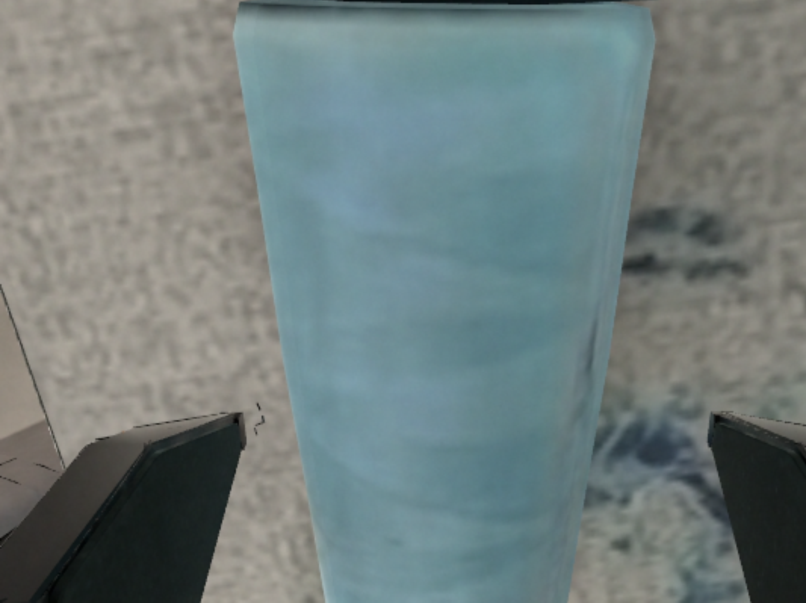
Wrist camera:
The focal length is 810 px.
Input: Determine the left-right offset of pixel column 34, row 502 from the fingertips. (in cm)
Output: left 16.1 centimetres
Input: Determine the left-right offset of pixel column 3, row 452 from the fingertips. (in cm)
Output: left 19.7 centimetres
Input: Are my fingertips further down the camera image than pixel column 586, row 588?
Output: no
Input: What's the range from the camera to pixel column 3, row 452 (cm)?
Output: 33.3 centimetres
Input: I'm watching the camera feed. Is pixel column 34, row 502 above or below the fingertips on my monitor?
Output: below
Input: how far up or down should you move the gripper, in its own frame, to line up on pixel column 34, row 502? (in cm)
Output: down 11.4 centimetres
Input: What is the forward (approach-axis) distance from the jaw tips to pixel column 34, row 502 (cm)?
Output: 13.8 centimetres
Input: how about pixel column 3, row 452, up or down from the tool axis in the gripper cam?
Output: down
